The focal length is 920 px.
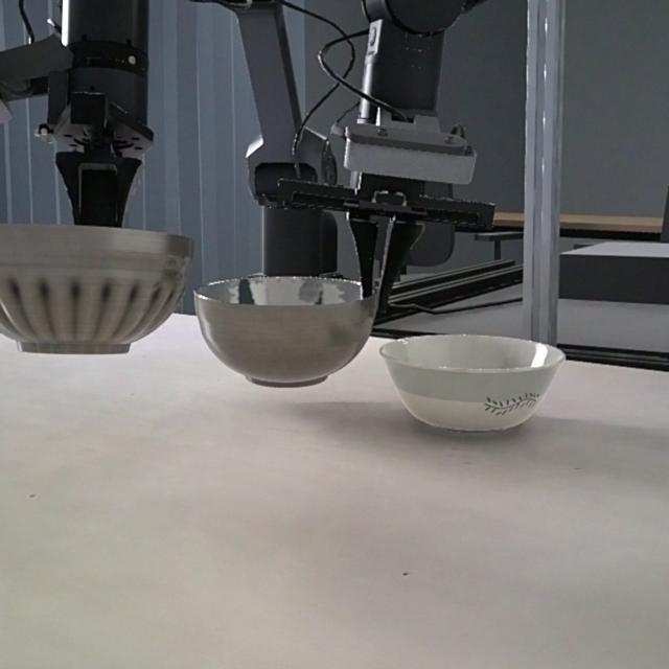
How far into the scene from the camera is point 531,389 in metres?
0.62

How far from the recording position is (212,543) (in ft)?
1.47

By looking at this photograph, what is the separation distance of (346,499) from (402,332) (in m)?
0.65

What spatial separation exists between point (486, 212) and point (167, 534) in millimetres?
361

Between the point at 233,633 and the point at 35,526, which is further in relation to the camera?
the point at 35,526

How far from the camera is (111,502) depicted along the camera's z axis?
1.646 ft

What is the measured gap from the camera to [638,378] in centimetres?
81.6

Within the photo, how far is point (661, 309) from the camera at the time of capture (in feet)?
4.20

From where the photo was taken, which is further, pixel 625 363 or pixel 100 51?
pixel 625 363

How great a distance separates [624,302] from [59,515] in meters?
1.06

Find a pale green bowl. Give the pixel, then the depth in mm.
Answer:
[468, 365], 718 mm

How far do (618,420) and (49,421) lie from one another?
414 mm

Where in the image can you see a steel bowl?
(285, 329)

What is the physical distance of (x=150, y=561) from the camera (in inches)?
16.75

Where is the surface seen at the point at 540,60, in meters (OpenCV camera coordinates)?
(0.218, -0.290, 0.972)

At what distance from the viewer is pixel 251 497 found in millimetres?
512

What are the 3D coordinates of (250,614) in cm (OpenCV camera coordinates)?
(-3.4, 11.4, 37.6)

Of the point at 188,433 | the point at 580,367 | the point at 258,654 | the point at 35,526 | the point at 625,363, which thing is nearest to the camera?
the point at 258,654

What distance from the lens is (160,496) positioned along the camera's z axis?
512mm
